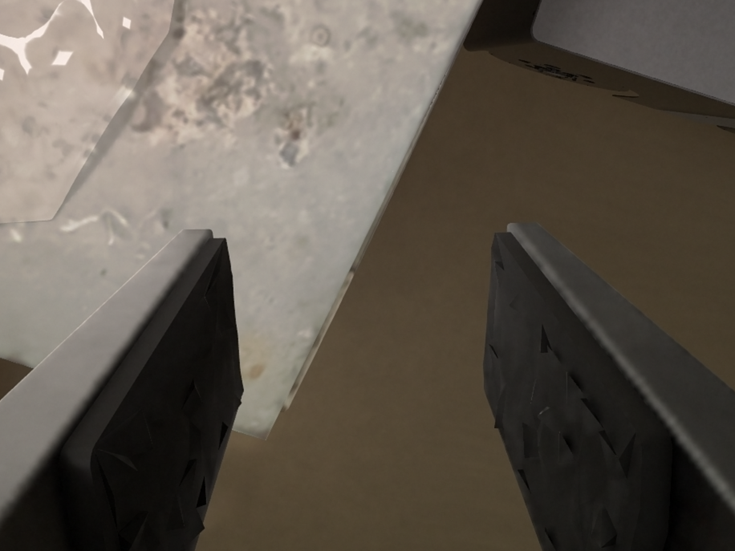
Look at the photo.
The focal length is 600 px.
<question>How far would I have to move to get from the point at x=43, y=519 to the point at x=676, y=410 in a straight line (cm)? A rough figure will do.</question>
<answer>4 centimeters.</answer>
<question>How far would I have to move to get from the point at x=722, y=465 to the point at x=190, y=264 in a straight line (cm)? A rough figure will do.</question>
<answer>5 centimeters.</answer>
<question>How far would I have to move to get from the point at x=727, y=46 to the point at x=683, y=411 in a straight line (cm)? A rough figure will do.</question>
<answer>63 centimeters.</answer>
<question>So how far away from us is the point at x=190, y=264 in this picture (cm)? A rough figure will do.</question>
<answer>7 centimeters.</answer>
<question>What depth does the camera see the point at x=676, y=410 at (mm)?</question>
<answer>40 millimeters.</answer>
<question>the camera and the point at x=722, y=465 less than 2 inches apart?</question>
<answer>Yes.</answer>
